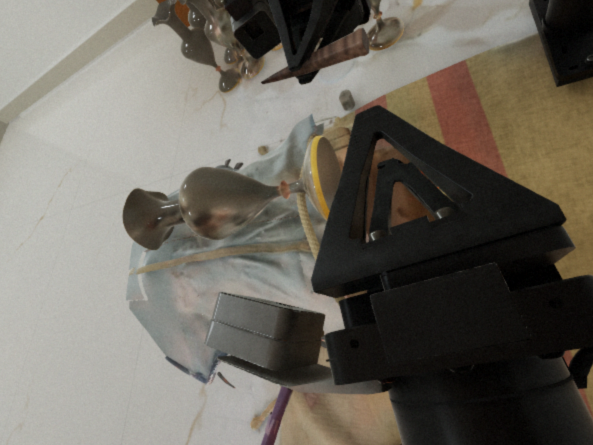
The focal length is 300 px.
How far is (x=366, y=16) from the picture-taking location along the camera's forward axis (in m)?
0.293

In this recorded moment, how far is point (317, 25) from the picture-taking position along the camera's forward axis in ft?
0.786

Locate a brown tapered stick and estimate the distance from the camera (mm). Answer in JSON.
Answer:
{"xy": [339, 53], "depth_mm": 232}

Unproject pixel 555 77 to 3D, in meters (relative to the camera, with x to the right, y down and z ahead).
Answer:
(0.386, -0.216, 0.455)

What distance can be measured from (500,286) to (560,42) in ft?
1.881

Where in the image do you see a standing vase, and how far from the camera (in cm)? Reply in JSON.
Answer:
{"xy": [201, 47], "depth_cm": 78.3}

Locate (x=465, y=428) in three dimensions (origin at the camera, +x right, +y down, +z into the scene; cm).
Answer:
(4.6, 5.6, 8.1)

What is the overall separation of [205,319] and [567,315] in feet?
1.246

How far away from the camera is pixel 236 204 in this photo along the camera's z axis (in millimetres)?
304

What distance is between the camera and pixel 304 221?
0.291m

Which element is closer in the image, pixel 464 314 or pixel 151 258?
pixel 464 314

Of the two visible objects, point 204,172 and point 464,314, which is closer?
point 464,314

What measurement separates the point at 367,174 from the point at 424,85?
564mm

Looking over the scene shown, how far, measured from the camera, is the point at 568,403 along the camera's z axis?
0.264 ft

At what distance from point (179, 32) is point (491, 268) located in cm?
91.5

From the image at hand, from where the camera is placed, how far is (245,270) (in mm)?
318

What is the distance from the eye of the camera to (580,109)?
44.4 cm

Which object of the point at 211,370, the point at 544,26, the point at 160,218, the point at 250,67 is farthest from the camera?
the point at 250,67

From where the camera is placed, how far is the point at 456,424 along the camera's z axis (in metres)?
0.082
